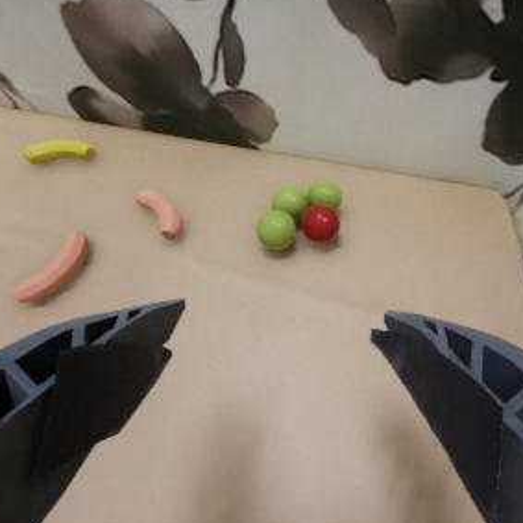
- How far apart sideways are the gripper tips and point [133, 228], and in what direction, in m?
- Roughly 0.142 m left.
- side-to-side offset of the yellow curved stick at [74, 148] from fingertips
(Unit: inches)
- 8.9 in left, roughly.
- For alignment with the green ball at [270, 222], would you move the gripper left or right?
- Hmm, left.
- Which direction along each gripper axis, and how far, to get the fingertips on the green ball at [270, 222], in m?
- You'd move 0.014 m left, 0.014 m up and 0.138 m forward.
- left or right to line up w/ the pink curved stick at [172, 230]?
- For the pink curved stick at [172, 230], it's left.
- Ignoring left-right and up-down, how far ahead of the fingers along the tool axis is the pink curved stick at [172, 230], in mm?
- Approximately 152 mm.
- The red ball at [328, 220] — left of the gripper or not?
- No
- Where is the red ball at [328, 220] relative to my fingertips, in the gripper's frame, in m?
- In the gripper frame, the offset from the fingertips to the red ball at [328, 220] is 0.033 m right, 0.014 m up and 0.144 m forward.
